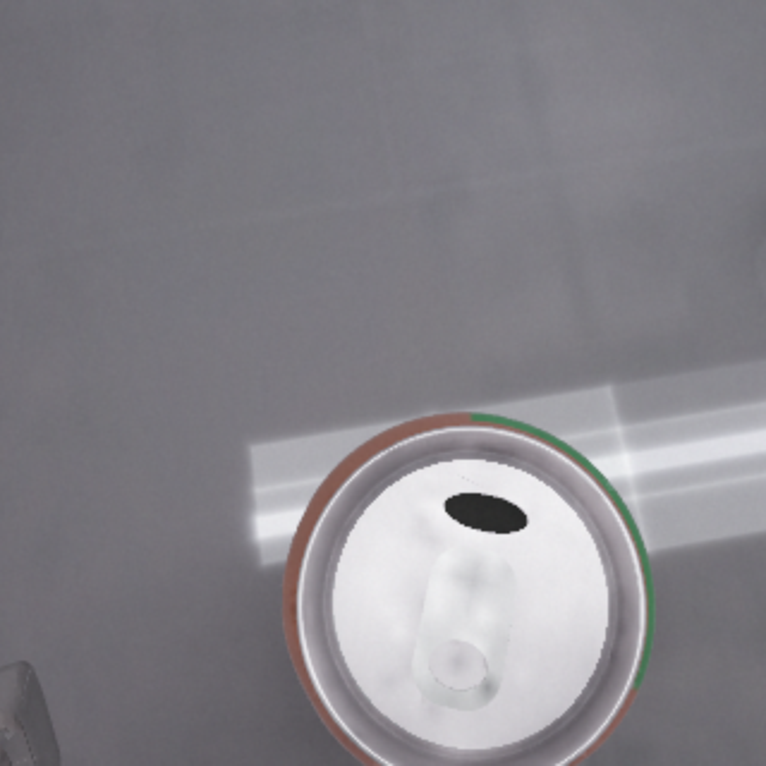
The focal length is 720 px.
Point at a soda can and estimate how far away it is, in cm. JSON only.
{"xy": [518, 630], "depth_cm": 11.3}
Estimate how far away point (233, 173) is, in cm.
26.9
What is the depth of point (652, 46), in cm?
28.2
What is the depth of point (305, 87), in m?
0.278
